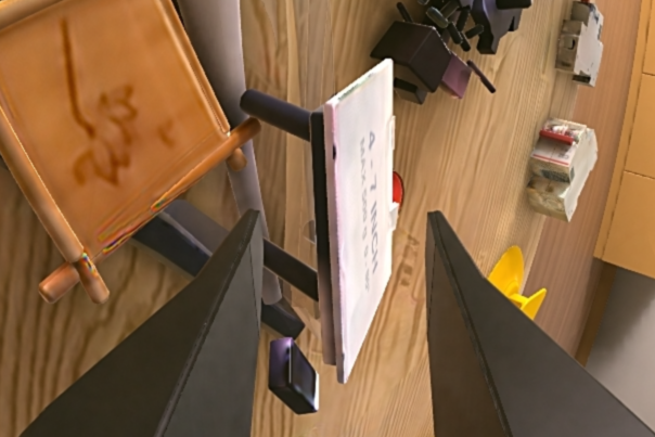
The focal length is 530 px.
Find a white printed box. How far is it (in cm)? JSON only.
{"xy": [361, 119], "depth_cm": 16.4}
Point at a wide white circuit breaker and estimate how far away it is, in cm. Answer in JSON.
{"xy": [568, 151], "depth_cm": 40.2}
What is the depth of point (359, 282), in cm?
17.8
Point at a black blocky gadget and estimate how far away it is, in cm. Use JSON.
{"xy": [409, 42], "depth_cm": 22.9}
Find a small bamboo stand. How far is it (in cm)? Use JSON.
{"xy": [46, 76], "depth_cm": 11.3}
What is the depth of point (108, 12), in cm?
12.8
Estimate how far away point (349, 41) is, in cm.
22.8
